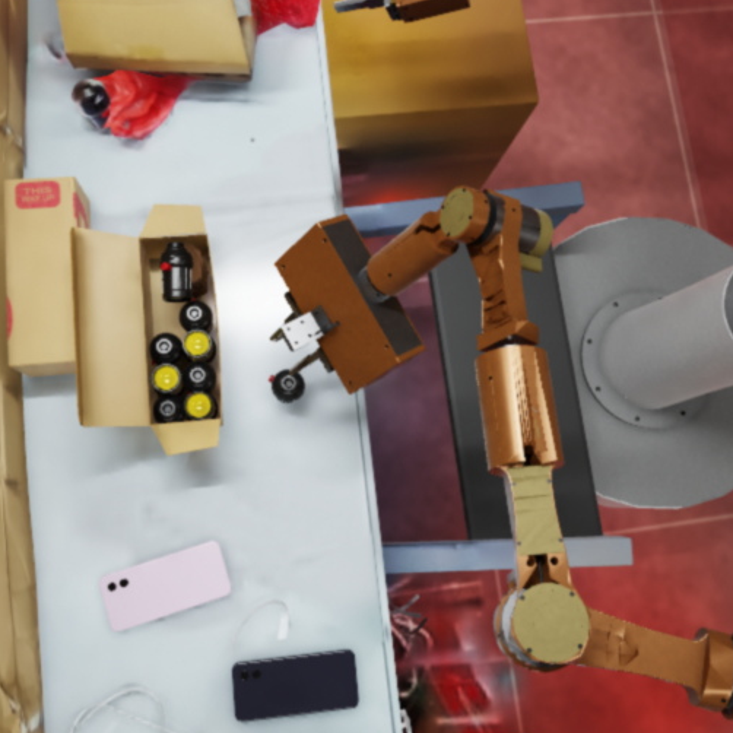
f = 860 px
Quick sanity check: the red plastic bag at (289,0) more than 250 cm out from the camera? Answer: No
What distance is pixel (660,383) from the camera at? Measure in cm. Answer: Approximately 139.9 cm
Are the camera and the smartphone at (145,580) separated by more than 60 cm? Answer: Yes
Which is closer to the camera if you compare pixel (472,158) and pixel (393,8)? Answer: Pixel (393,8)
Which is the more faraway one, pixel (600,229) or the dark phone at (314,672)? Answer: Pixel (600,229)
